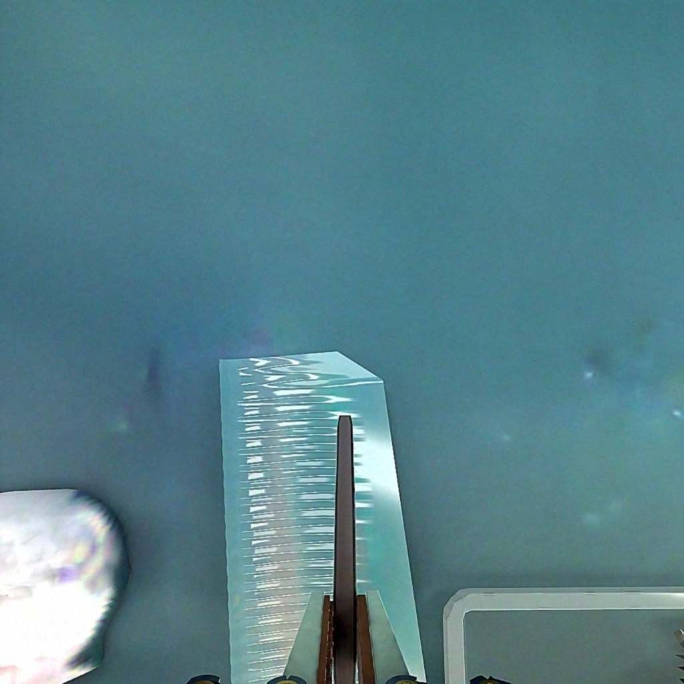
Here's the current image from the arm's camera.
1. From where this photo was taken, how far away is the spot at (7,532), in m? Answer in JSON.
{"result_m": 0.164}
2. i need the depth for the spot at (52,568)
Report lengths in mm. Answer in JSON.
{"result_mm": 161}
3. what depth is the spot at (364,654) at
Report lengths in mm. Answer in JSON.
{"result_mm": 125}
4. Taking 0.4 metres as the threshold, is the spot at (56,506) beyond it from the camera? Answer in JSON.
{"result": false}
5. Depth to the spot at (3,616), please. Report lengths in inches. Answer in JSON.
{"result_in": 6.2}
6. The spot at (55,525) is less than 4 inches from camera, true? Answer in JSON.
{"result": false}
